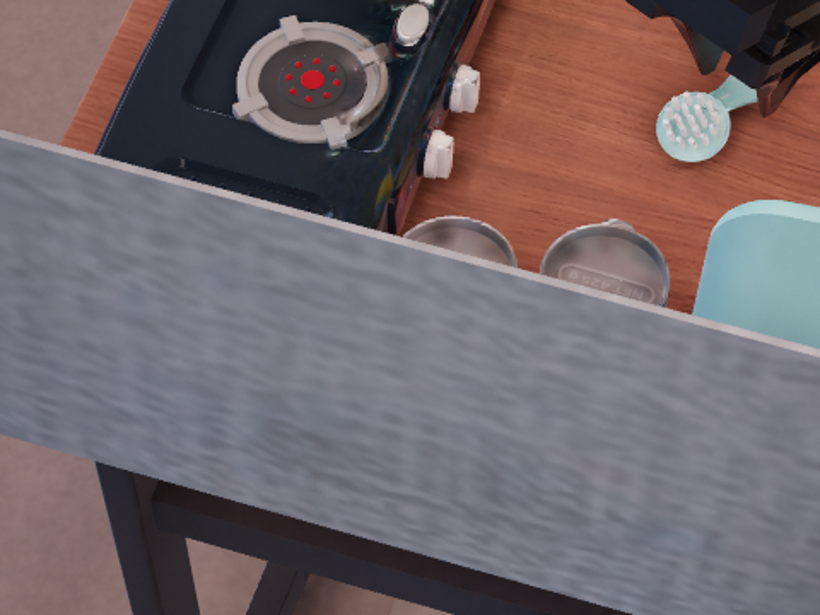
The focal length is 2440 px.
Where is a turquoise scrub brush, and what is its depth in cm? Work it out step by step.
Location: (677, 128)
Edge pixels: (677, 95), (729, 135)
Apparent span = sqrt((729 - 677)**2 + (135 - 95)**2) = 66 px
True span ~ 3.9 cm
Distance = focal length * true span / apparent span = 2440 * 3.9 / 66 = 144.2 cm
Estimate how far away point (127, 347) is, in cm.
124.1
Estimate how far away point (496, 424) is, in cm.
119.5
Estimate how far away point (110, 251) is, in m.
1.167
